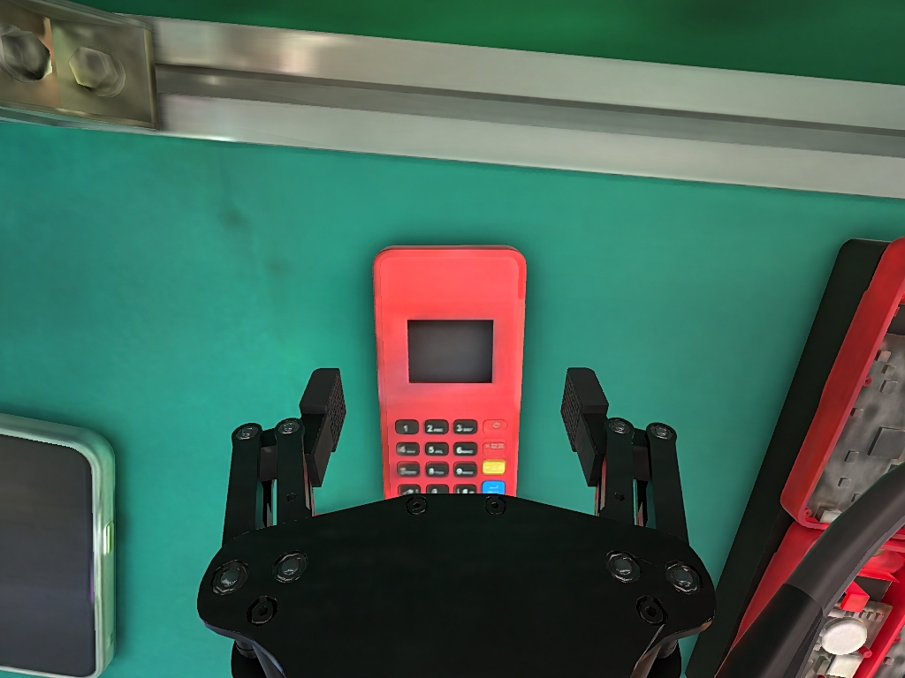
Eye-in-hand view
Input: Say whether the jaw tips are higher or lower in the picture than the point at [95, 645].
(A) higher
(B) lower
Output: A
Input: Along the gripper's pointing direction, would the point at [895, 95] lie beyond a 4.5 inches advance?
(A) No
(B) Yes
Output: A
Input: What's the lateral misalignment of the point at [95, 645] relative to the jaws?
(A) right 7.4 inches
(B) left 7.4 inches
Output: B
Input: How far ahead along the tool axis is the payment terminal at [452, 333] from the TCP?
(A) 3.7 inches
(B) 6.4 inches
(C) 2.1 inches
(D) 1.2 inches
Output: C
